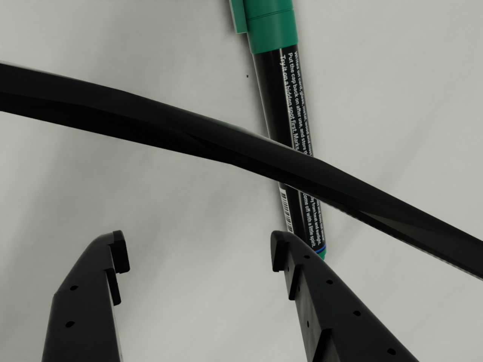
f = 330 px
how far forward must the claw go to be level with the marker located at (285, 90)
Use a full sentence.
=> Depth-wise, along the approach, the marker located at (285, 90) lies in front of the fingers by 3.7 centimeters.
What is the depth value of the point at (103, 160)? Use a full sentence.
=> Seen from the camera, the point at (103, 160) lies at a depth of 13.5 centimeters.
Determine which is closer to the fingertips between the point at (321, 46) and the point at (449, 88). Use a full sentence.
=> Of the two candidates, the point at (321, 46) and the point at (449, 88), the one nearest the TCP is the point at (321, 46).
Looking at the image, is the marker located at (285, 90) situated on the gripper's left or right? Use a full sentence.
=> To reach the marker located at (285, 90), the hand has to go right.
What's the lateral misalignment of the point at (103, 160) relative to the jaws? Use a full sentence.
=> Measured sideways from the fingers, the position of the point at (103, 160) is 5.1 centimeters left.
